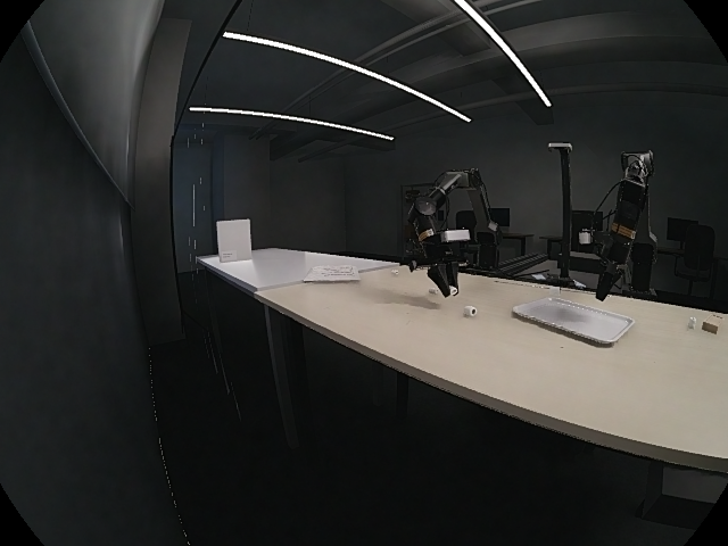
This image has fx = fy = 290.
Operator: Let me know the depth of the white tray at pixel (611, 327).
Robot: 0.434 metres
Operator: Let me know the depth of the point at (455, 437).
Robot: 1.135 metres
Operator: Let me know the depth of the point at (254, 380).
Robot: 1.670 metres
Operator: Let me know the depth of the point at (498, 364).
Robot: 0.378 metres
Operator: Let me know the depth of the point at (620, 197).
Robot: 0.395 metres
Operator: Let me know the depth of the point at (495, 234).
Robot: 0.974 metres
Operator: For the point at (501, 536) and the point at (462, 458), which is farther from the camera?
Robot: The point at (462, 458)
